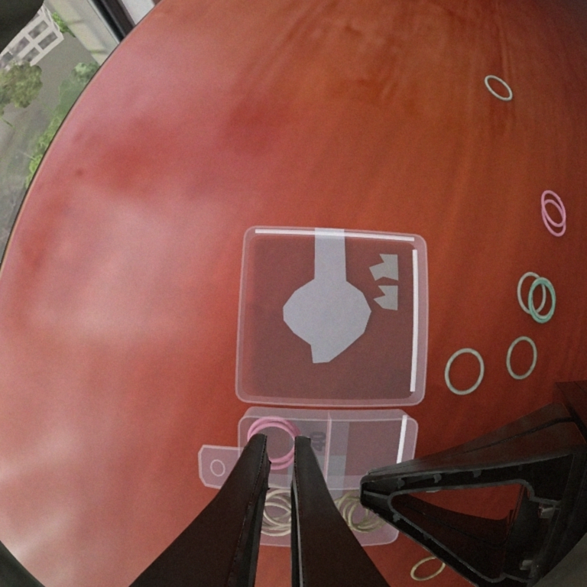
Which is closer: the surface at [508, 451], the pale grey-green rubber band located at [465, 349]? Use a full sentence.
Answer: When the surface at [508, 451] and the pale grey-green rubber band located at [465, 349] are compared by distance to the camera, the closer is the surface at [508, 451].
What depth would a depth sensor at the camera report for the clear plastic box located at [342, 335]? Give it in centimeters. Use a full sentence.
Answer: The estimated depth of the clear plastic box located at [342, 335] from the camera is 11 cm.
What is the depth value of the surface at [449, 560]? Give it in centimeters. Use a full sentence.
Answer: The distance from the camera to the surface at [449, 560] is 6 cm.
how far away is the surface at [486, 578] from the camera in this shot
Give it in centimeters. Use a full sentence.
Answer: From the lens, the surface at [486, 578] is about 5 cm away.
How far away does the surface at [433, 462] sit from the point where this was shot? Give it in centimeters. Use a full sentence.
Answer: The surface at [433, 462] appears at a camera distance of 8 cm.
